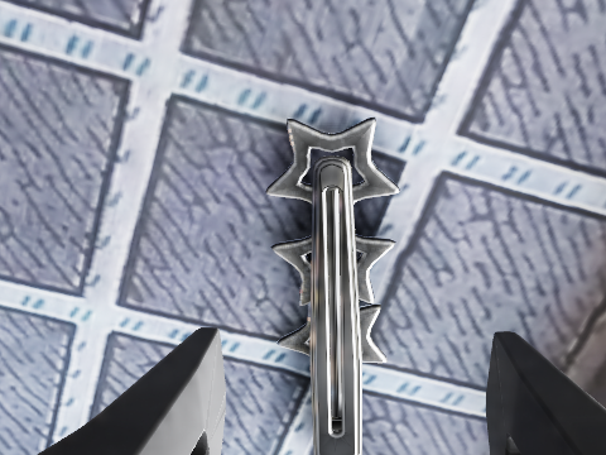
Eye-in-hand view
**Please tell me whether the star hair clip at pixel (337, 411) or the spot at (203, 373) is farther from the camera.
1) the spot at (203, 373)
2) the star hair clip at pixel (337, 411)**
2) the star hair clip at pixel (337, 411)

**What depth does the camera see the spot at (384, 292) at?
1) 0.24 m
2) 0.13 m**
2) 0.13 m

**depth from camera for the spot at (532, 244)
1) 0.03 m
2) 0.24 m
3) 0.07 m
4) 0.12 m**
4) 0.12 m

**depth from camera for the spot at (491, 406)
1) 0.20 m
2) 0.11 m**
2) 0.11 m

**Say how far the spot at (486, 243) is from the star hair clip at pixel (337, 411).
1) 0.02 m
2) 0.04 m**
2) 0.04 m

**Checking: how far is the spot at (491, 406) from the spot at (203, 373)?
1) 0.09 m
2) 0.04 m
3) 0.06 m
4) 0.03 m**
2) 0.04 m

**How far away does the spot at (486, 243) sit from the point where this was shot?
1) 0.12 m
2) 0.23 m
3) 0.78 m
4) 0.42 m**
1) 0.12 m

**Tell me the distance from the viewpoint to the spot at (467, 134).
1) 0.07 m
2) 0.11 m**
2) 0.11 m

